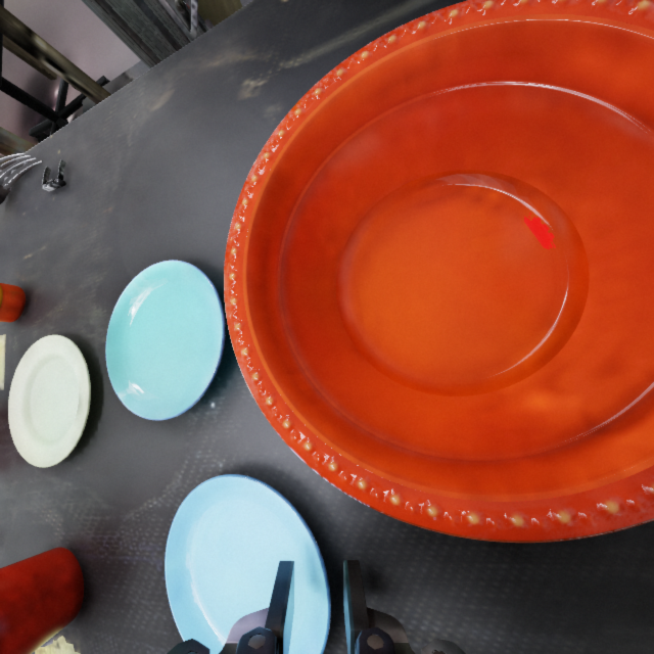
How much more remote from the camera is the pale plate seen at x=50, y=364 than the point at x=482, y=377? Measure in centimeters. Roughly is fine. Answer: 11 centimetres
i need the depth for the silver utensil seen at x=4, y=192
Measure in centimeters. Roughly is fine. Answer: 30 centimetres
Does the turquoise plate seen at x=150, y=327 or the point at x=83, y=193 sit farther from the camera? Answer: the point at x=83, y=193
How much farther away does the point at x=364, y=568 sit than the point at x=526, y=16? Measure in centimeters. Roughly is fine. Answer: 5 centimetres
